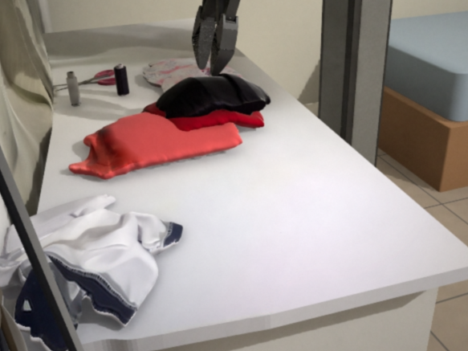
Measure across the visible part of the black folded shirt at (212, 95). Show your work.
Actual span: about 17.7 cm
Edge pixels: (159, 97), (266, 93)
Span in pixels = sqrt((266 - 159)^2 + (97 - 93)^2) = 107 px
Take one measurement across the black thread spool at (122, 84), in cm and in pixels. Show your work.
Actual span: about 6.2 cm
Edge pixels: (119, 63), (124, 96)
Span in pixels = sqrt((124 - 119)^2 + (96 - 63)^2) = 33 px
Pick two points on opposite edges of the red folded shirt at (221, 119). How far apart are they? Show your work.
Actual span: about 15.1 cm
Edge pixels: (171, 122), (263, 117)
Span in pixels = sqrt((263 - 171)^2 + (122 - 117)^2) = 92 px
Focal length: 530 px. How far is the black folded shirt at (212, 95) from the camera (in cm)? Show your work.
Depth = focal length * actual span / span in pixels = 530 * 17.7 / 107 = 87.7 cm
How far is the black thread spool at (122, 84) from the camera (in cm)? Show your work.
Depth = focal length * actual span / span in pixels = 530 * 6.2 / 33 = 99.6 cm
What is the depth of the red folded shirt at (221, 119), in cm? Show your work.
Depth = focal length * actual span / span in pixels = 530 * 15.1 / 92 = 87.0 cm
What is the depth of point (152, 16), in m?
2.346
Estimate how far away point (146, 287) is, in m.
0.524
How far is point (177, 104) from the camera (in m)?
0.846
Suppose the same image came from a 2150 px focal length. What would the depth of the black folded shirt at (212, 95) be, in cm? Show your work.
Depth = focal length * actual span / span in pixels = 2150 * 17.7 / 107 = 355.7 cm
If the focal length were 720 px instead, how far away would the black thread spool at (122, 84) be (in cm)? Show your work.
Depth = focal length * actual span / span in pixels = 720 * 6.2 / 33 = 135.3 cm
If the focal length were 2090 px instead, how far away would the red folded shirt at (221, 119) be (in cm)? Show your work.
Depth = focal length * actual span / span in pixels = 2090 * 15.1 / 92 = 343.0 cm
